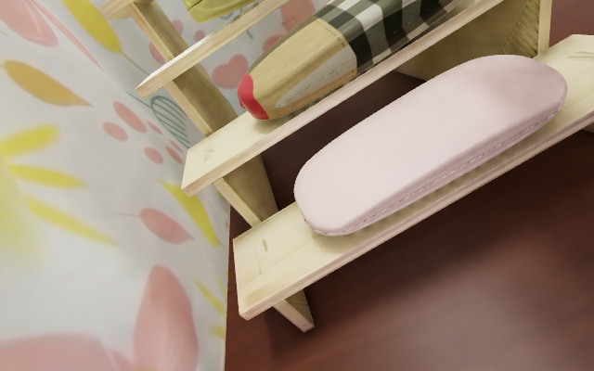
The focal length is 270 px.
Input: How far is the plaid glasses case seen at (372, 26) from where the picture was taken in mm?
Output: 154
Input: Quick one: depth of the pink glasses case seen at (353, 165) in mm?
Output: 154
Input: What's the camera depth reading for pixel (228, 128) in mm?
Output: 227
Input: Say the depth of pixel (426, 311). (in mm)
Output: 165
